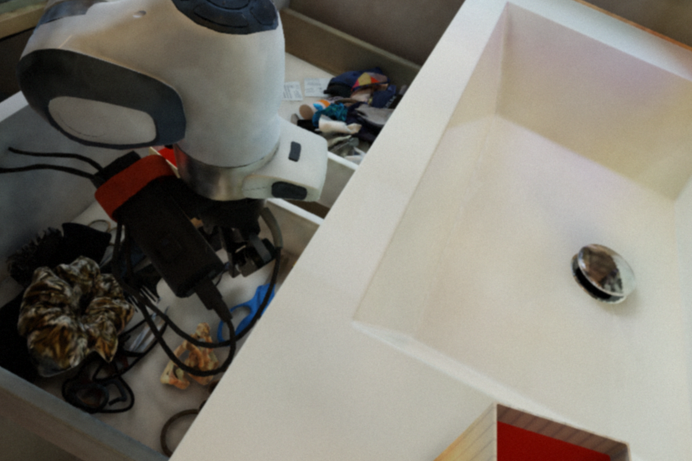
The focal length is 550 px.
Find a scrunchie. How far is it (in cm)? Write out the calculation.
Pixel: (45, 330)
Opposite edges: (60, 264), (87, 356)
Span in the image = sqrt((87 - 60)^2 + (356 - 264)^2) = 96 px
Real span: about 9.1 cm
Depth = focal length * real span / span in the image = 550 * 9.1 / 96 = 52.1 cm
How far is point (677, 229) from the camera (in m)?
0.69
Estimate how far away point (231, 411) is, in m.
0.28
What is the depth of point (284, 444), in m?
0.28
